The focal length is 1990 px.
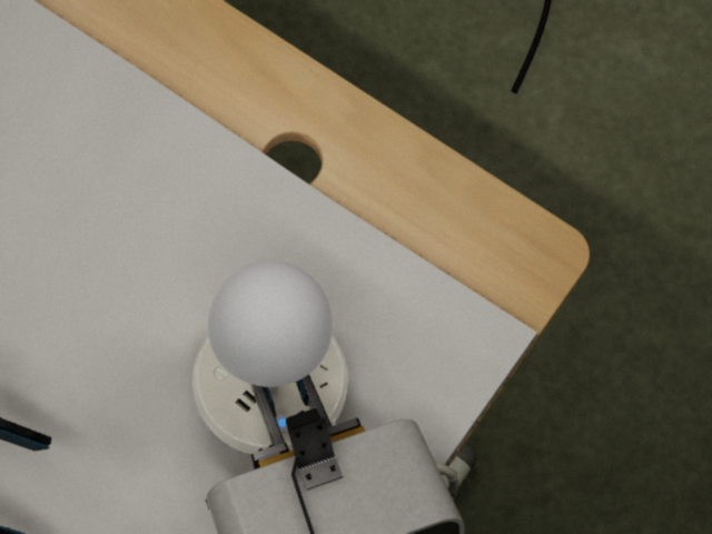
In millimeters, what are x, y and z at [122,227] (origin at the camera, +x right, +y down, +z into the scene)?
(-188, -32, 1609)

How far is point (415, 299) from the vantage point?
1596mm

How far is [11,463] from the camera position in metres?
1.541

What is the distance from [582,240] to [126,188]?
37.6 cm

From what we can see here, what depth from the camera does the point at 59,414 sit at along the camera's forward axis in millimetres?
1556

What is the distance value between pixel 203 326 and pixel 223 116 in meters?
0.194

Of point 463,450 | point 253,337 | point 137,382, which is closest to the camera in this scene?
point 253,337

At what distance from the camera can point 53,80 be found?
165.1cm

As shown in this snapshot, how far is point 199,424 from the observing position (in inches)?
61.26

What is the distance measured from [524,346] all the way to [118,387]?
323mm

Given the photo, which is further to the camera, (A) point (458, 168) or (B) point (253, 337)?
(A) point (458, 168)

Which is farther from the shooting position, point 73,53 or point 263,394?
point 73,53

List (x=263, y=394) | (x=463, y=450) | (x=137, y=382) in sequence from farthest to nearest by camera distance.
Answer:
(x=463, y=450), (x=137, y=382), (x=263, y=394)

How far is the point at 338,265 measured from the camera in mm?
1604

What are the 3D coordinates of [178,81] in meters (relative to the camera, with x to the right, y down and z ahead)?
(-0.149, -0.156, 1.678)

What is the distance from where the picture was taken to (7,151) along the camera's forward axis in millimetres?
1629

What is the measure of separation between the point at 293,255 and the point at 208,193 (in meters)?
0.087

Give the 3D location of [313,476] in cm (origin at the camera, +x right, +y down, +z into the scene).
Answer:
(-3.0, 14.7, 139.2)

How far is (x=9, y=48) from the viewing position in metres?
1.660

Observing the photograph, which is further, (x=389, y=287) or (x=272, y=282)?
(x=389, y=287)

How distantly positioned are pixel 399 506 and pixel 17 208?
0.439 m

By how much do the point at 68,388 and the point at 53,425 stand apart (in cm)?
3.1

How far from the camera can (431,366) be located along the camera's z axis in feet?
5.175
